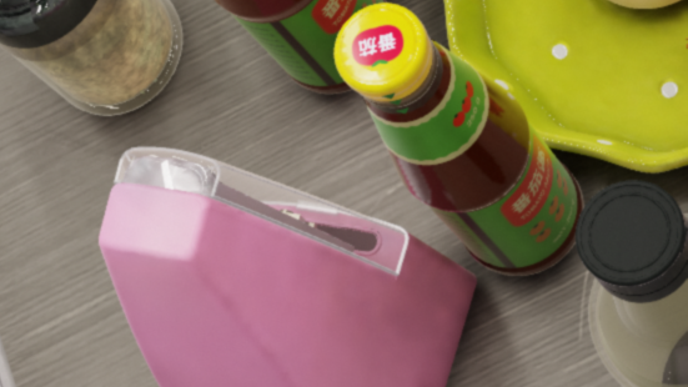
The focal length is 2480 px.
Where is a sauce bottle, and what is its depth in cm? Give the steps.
Position in the image: (476, 172)
Edges: (428, 206), (529, 121)
Apparent span = sqrt((529 - 428)**2 + (206 - 121)**2) = 132 px
Real span ~ 4.9 cm
Depth = focal length * real span / apparent span = 2480 * 4.9 / 132 = 92.1 cm
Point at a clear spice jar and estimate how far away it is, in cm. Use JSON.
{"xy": [96, 41], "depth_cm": 102.8}
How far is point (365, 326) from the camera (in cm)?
93.1
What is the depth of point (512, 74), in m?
1.019
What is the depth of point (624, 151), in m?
0.975
